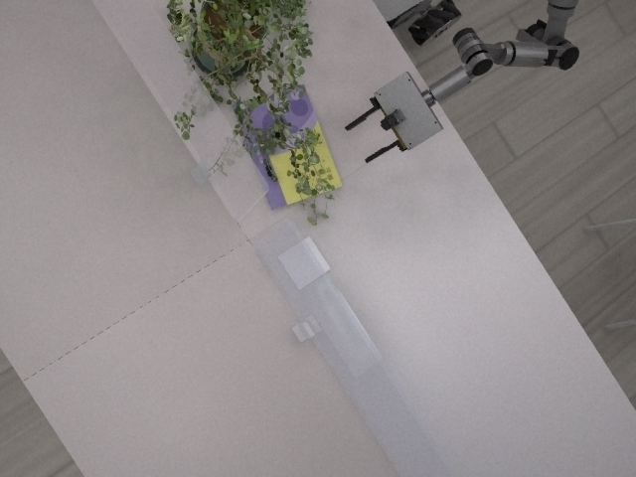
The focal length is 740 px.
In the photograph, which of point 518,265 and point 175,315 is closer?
point 175,315

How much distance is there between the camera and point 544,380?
1.760m

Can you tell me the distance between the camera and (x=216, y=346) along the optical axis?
1550 mm

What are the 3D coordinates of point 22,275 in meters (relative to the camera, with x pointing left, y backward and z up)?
(0.588, -1.464, -0.074)

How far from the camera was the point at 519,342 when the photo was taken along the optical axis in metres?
1.758

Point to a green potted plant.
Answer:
[236, 32]

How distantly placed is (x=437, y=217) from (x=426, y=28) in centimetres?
104.2

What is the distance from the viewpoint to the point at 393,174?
5.705ft

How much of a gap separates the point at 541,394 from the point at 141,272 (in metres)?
0.970

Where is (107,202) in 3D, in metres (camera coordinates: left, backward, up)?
(0.439, -1.537, 0.076)

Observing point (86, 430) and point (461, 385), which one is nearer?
point (86, 430)

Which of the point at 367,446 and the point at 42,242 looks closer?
the point at 42,242

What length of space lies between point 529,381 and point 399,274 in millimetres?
405

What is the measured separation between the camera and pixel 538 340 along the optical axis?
177.4cm

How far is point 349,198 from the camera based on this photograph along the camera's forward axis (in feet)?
5.565

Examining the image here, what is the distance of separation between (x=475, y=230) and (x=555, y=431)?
0.512 m

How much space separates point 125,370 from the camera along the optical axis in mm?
1490

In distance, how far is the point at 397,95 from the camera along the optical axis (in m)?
1.546
